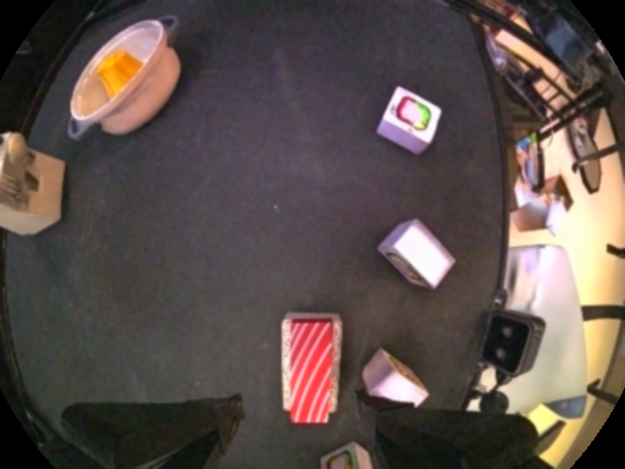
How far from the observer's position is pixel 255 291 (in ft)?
0.540

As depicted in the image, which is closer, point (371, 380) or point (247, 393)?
point (371, 380)

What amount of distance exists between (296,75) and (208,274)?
0.181 metres

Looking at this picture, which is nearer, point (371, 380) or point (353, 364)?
point (371, 380)

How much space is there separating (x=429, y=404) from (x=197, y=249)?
0.767ft

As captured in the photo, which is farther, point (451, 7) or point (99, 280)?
point (451, 7)

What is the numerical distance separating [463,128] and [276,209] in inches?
7.05

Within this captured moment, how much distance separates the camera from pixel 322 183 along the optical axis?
0.170m

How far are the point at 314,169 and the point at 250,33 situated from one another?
176 mm

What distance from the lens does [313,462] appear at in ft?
0.497

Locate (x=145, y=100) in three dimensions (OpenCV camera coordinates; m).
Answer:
(-0.143, -0.114, 0.148)

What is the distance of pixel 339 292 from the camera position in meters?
0.164

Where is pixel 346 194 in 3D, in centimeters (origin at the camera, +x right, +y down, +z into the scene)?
(2.4, -2.8, 16.9)

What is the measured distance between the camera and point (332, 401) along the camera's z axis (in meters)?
0.137

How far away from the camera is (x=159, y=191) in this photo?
0.172 meters

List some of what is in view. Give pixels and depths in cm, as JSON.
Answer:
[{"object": "round container", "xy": [142, 108], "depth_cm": 15.1}, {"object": "white sushi slice", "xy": [427, 252], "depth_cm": 12.6}]

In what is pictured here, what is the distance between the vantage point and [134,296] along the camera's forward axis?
6.51 inches

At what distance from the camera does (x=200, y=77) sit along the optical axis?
180 millimetres
